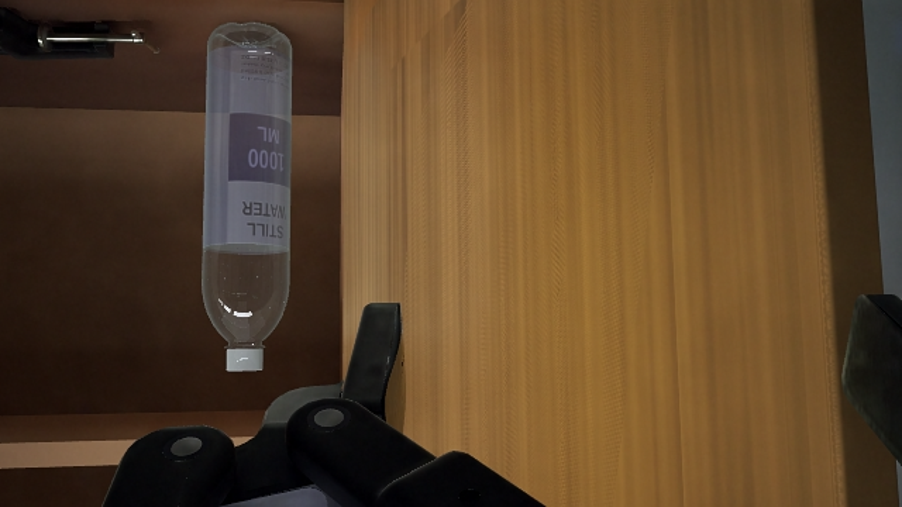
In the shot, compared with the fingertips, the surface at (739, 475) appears lower.
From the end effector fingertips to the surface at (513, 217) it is 192 mm.
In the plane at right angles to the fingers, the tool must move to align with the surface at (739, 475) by 46 mm to the right and 67 mm down.
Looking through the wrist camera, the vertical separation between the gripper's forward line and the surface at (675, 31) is 42 mm up.
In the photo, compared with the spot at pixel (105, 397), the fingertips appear higher.
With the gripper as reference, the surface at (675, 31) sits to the right.
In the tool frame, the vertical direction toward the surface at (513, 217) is down.
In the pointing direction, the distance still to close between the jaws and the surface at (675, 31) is 113 mm.
